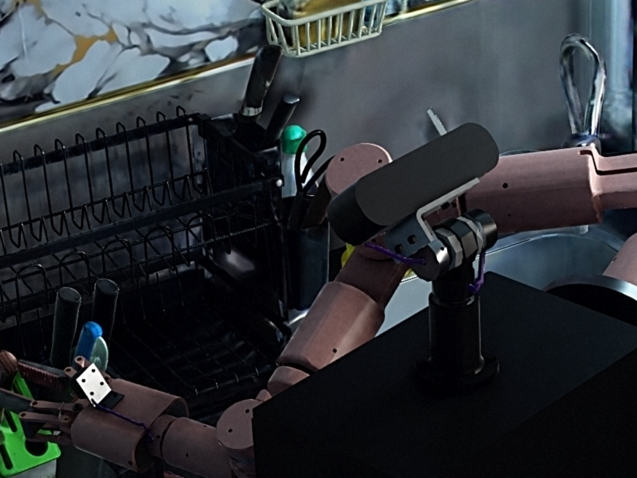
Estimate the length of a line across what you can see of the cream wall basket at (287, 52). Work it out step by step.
True span ≈ 15.2 cm
Opposite edges: (266, 32), (385, 11)
Span in pixels = sqrt((385 - 266)^2 + (32 - 11)^2) = 121 px
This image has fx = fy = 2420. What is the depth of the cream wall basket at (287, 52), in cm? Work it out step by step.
Depth = focal length * true span / span in pixels = 2420 * 15.2 / 121 = 304.0 cm
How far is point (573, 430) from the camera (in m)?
1.910
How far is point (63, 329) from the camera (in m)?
2.542
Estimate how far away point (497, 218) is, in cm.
225.5
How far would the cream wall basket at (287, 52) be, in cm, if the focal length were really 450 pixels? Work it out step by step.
Depth = focal length * true span / span in pixels = 450 * 15.2 / 121 = 56.5 cm
